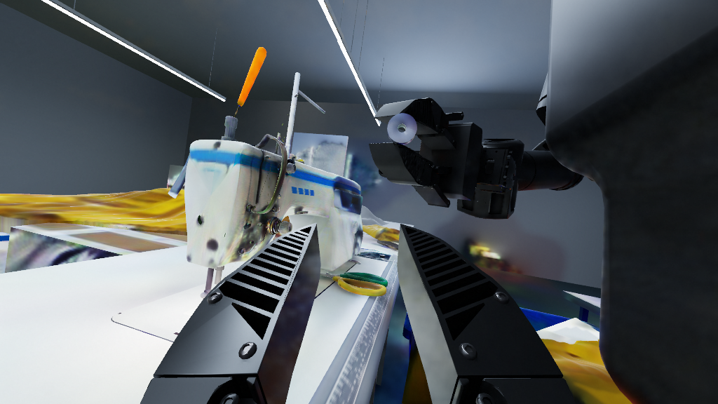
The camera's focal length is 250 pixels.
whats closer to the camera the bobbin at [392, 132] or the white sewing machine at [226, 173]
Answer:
The bobbin, I think.
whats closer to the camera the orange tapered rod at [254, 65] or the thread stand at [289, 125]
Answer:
The orange tapered rod, I think.
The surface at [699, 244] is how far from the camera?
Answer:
Approximately 11.3 cm.
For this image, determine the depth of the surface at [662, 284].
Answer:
That's 12.9 cm.
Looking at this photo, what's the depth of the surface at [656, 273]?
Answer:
About 13.2 cm from the camera.
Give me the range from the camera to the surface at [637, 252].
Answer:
I'd say 14.5 cm.
